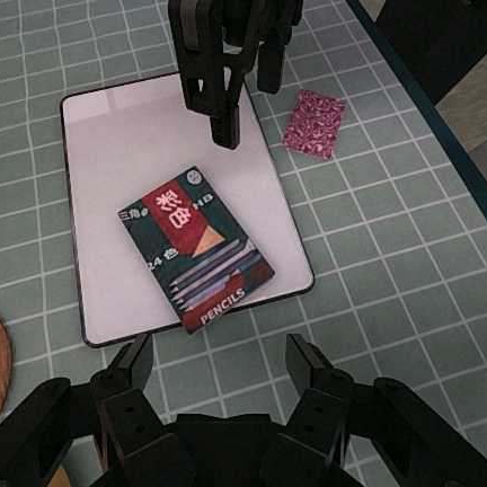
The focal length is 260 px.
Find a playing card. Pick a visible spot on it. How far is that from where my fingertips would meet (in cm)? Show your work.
Where the fingertips would meet: at (219, 347), depth ≈ 15.3 cm
Playing card: at (303, 132), depth ≈ 29.4 cm
Ahead = object depth - fingertip depth = 29.4 - 15.3 = 14.1 cm
Right of the fingertips ≈ 9.9 cm
Down from the fingertips ≈ -18.8 cm
Total distance = sqrt(ahead^2 + right^2 + down^2) = sqrt(14.1^2 + 9.9^2 + (-18.8)^2) = 25.5 cm
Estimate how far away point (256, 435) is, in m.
0.08
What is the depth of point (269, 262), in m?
0.25
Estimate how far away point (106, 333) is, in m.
0.23
